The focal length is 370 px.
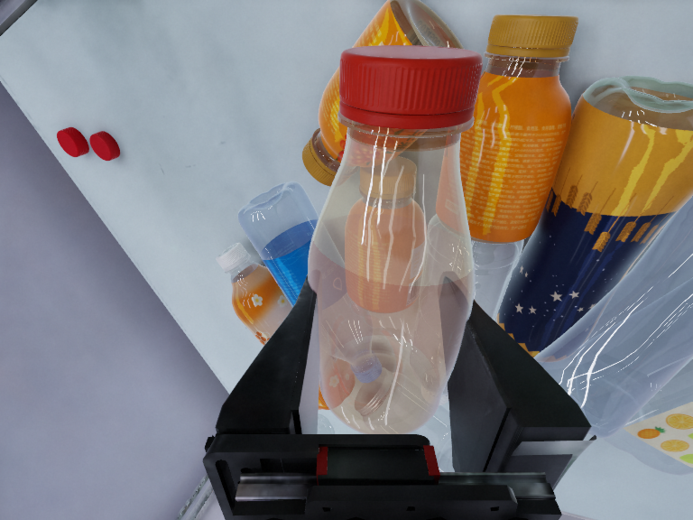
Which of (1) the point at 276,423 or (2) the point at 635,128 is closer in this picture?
(1) the point at 276,423

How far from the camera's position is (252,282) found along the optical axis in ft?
1.244

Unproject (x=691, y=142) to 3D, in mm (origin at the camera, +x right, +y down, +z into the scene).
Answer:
(147, -50, 157)

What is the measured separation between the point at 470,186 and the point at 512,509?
16.1cm

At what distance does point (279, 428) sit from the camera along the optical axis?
0.100 m

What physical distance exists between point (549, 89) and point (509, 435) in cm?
16.5

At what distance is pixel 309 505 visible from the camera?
8.6 centimetres

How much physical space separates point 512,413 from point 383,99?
0.306 ft

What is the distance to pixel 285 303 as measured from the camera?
389 millimetres

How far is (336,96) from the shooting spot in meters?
0.216

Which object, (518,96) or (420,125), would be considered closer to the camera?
(420,125)

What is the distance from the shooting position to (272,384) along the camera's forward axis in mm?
112

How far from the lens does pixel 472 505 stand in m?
0.086

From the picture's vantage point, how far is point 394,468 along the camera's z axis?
0.092 metres

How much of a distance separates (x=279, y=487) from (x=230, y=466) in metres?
0.015

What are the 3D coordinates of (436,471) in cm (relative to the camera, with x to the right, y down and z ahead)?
(2.2, 5.3, 9.1)

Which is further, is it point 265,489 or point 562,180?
point 562,180
